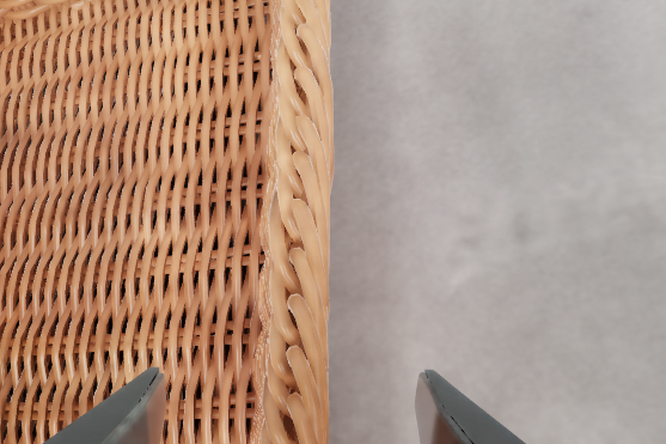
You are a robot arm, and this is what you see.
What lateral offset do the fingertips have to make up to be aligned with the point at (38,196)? Maybe 0.090 m to the left.
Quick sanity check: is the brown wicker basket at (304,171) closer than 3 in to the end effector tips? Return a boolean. True
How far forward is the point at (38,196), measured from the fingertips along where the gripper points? Roughly 0.117 m.
